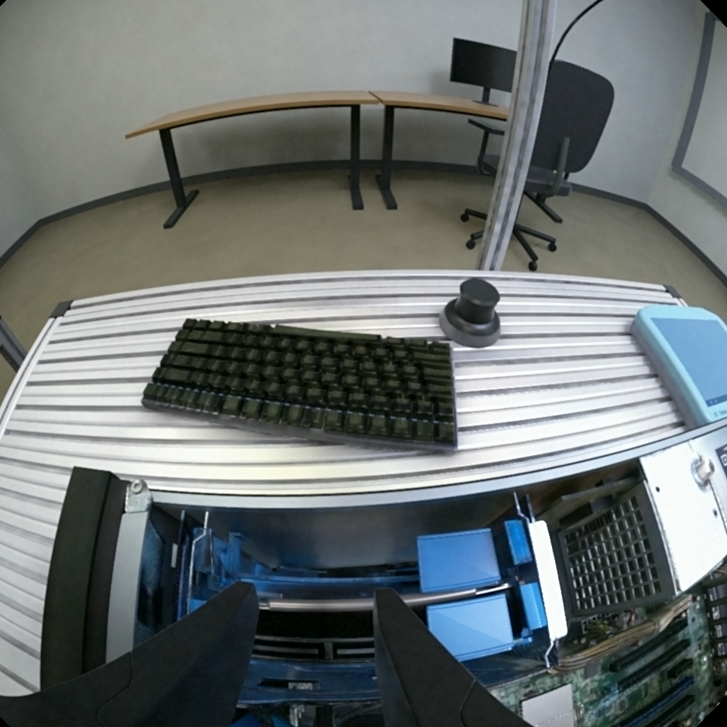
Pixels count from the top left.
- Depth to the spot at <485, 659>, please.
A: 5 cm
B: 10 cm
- B
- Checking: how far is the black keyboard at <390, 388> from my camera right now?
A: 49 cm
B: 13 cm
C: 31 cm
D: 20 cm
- C
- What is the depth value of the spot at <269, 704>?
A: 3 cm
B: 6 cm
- B
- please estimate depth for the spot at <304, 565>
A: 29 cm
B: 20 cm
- B
